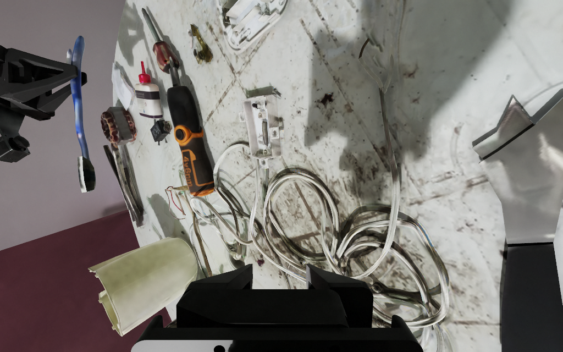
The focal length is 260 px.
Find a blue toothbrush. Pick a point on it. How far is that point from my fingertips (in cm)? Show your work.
Where the fingertips would meet: pixel (279, 272), depth ≈ 19.4 cm
Blue toothbrush: pixel (89, 183), depth ≈ 33.7 cm
Forward = object depth − fingertip depth = 33.7 − 19.4 = 14.3 cm
Right of the fingertips ≈ -25.0 cm
Down from the fingertips ≈ -6.2 cm
Total distance = √(forward² + right² + down²) = √(14.3² + (-25.0)² + (-6.2)²) = 29.5 cm
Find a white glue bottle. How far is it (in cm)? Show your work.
Position in the image: (149, 95)
Opposite edges: (145, 82), (151, 118)
Size in pixels = √((151 − 145)² + (118 − 82)²) = 36 px
Real size ≈ 6.6 cm
Distance from the camera = focal length × real size ÷ size in pixels = 260 × 6.6 ÷ 36 = 47.7 cm
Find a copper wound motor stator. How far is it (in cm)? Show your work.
Position in the image: (122, 132)
Opposite edges: (112, 106), (124, 144)
Size in pixels = √((124 − 112)² + (144 − 106)²) = 40 px
Real size ≈ 9.4 cm
Distance from the camera = focal length × real size ÷ size in pixels = 260 × 9.4 ÷ 40 = 61.1 cm
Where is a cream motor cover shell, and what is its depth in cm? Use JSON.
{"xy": [127, 286], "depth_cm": 46.5}
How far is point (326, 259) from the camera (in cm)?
30.5
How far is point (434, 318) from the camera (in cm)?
21.8
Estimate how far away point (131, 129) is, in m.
0.604
